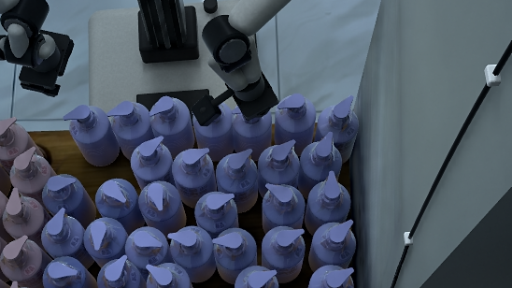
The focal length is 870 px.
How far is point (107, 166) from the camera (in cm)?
185.2
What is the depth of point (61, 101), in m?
2.596
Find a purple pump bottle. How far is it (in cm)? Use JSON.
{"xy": [328, 246], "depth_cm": 157.4}
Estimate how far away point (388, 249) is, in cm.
131.9
